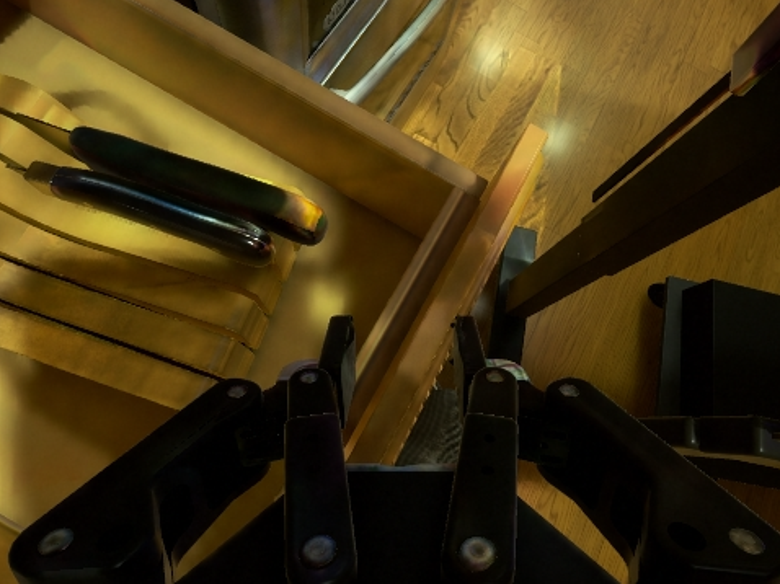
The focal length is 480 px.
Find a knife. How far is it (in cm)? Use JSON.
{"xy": [248, 247], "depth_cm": 23.3}
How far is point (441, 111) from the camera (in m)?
1.279
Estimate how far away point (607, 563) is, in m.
1.037
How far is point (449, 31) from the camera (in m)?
1.105
